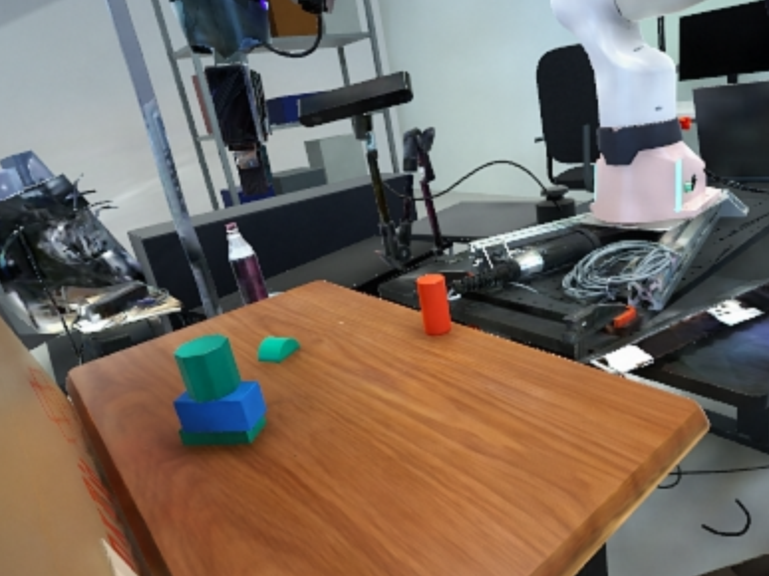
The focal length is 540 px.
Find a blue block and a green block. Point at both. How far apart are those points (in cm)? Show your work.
Blue block: at (249, 404), depth ≈ 42.3 cm
Green block: at (203, 384), depth ≈ 41.0 cm
Offset across the image ≈ 3.5 cm
Depth offset = 42.3 - 41.0 = 1.3 cm
Distance = sqrt(offset across the image^2 + depth offset^2) = sqrt(3.5^2 + 1.3^2) = 3.7 cm
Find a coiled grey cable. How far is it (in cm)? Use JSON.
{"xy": [652, 255], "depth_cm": 65.2}
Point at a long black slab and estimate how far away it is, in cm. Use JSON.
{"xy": [756, 304], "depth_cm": 59.9}
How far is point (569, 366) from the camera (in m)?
0.48
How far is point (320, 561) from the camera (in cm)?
31.0
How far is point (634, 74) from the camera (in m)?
0.75
